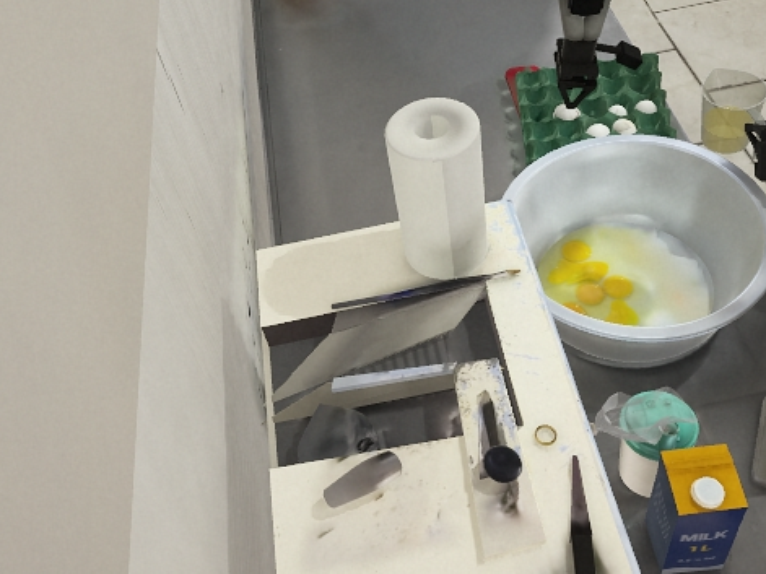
How wide does the white paper towel roll measure (centimetres)? A rough figure will do.
Answer: 10cm
How far do you reckon the large white bowl at (607, 236) is from the clear plastic measuring cup at (726, 134) (centimetres)? A rough figure will do.
Answer: 25cm
